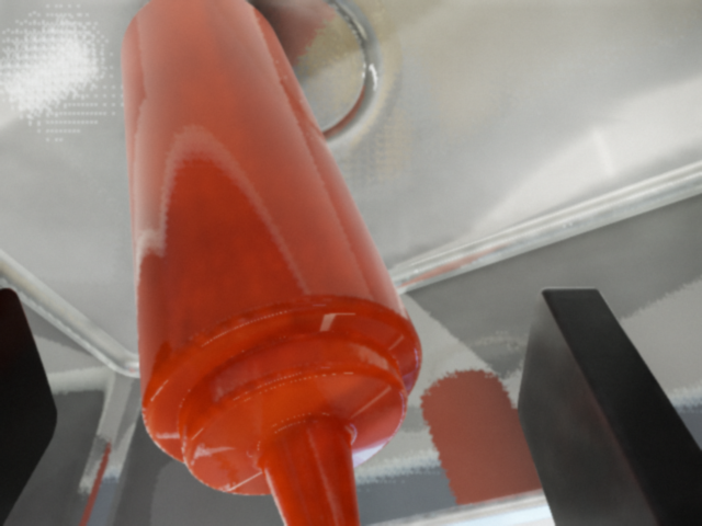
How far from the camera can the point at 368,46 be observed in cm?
13.5

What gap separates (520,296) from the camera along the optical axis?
16.2 cm

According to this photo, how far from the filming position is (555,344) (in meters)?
0.068

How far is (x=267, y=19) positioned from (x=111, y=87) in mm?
40

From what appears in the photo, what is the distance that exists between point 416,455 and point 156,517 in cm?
8.0

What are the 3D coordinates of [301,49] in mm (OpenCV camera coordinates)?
(-11, -47, 137)

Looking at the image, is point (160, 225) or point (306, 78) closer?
point (160, 225)

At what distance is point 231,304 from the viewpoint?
65 millimetres

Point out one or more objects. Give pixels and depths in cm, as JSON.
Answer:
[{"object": "red squeeze bottle", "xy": [251, 281], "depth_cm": 6.6}]

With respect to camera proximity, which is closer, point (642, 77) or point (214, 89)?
point (214, 89)

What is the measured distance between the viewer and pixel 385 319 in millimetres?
70

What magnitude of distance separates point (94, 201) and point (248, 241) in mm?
110

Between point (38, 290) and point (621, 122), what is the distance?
0.555 feet

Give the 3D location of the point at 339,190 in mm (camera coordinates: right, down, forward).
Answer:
(-2, -10, 86)

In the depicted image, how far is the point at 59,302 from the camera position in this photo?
19.2 centimetres

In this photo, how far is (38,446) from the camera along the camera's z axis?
0.081m

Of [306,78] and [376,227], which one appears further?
[376,227]

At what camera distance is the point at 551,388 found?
0.070 meters
